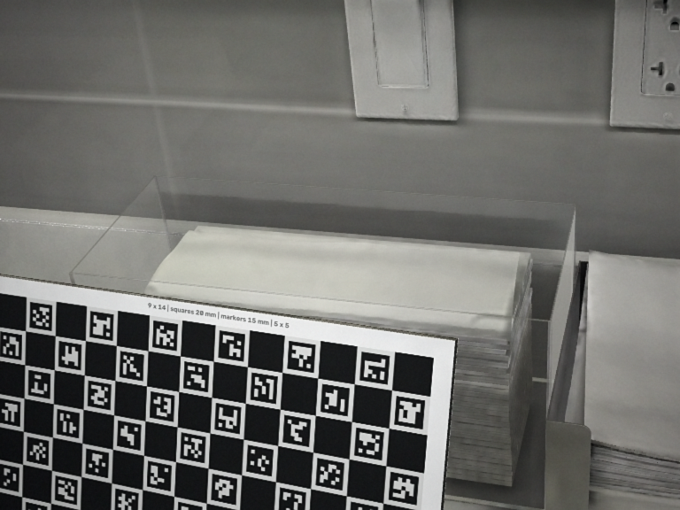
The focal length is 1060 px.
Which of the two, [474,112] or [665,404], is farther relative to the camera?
[474,112]

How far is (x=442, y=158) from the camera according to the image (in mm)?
731

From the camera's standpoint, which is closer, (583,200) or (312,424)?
(312,424)

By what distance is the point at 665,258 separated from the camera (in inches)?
28.45

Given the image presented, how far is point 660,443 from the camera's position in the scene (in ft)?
1.955

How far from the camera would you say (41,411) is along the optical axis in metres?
0.625

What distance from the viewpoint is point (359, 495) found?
56.0 centimetres

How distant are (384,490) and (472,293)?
0.156 meters

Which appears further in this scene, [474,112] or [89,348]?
[474,112]

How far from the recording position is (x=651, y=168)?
691mm

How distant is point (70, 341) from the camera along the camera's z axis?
61.2cm

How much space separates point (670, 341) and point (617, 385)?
0.050 m

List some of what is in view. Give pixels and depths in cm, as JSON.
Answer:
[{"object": "napkins", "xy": [626, 468], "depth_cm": 60.3}]

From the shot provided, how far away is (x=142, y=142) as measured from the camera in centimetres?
79.9

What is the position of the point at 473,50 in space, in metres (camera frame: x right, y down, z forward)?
(0.086, -0.131, 0.682)

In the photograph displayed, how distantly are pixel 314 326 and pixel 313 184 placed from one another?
9.25 inches

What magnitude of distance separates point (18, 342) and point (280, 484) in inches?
7.08

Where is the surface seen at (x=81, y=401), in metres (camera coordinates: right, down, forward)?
(-0.150, 0.085, 0.614)
